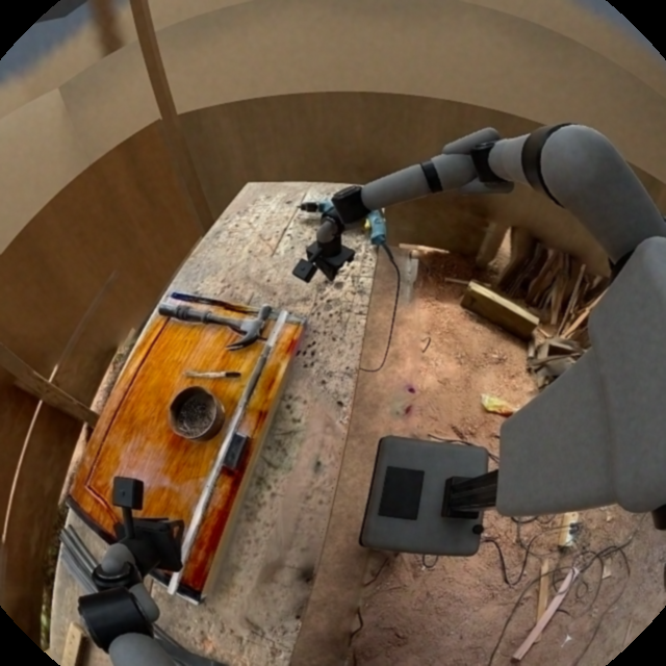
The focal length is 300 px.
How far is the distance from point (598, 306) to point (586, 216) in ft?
0.266

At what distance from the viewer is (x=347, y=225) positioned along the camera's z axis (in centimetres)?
55.8

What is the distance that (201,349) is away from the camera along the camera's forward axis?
674 mm

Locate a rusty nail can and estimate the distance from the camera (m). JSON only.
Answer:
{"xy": [191, 391], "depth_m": 0.583}

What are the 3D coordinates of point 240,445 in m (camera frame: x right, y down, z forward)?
(-0.174, 0.214, 0.516)

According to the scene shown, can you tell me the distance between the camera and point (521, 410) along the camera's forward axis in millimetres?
369

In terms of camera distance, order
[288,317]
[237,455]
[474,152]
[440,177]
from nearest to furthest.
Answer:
[474,152]
[440,177]
[237,455]
[288,317]

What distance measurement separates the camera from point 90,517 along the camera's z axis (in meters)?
0.427

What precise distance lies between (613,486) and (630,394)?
0.231 ft

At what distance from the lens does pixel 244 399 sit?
0.588 metres

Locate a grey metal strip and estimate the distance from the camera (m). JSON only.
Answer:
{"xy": [213, 479], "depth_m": 0.494}

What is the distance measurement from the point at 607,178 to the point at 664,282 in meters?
0.092

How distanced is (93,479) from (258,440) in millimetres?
450

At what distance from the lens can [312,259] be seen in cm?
63.4

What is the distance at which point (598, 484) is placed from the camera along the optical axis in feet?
0.544

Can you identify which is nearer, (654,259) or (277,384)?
(654,259)

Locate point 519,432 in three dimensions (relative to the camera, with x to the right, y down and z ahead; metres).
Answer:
(0.272, 0.145, 0.357)

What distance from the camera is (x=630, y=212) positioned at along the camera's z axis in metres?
0.143

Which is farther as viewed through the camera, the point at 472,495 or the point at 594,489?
the point at 472,495
